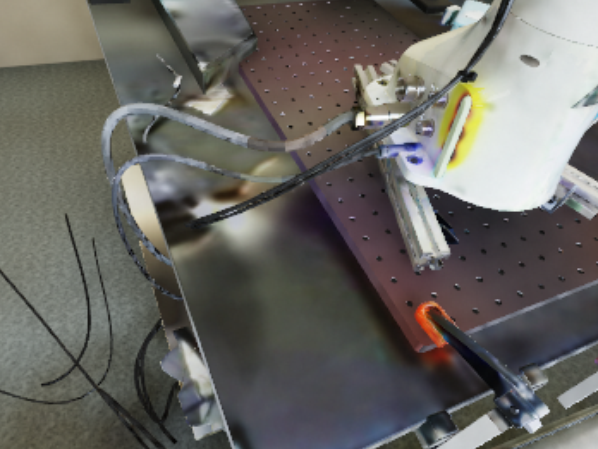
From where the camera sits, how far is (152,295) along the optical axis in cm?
116.5

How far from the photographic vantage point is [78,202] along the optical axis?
136.1 cm

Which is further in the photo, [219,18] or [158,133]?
[219,18]

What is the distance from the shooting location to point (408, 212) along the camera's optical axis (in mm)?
391

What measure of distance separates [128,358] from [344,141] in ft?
2.808

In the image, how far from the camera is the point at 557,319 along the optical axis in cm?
37.7

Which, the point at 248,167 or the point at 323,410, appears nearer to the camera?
the point at 323,410

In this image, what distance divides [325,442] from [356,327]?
0.317ft

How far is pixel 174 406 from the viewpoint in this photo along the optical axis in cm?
96.7

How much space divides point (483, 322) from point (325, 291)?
0.133m

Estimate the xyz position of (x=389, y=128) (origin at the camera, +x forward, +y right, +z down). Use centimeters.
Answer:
(31.2, 6.4, -6.8)

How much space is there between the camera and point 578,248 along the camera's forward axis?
423 millimetres

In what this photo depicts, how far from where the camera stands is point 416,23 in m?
0.764

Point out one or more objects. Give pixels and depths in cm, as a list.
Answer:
- thick cable (282, 145): 41.2 cm
- long grey box (205, 0): 65.2 cm

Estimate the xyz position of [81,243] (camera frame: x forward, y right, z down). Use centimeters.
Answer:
(125.2, -67.5, 6.1)

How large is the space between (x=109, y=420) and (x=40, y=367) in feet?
0.768

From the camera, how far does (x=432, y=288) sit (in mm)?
366

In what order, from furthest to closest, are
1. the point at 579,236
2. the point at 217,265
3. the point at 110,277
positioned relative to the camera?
the point at 110,277 > the point at 579,236 > the point at 217,265
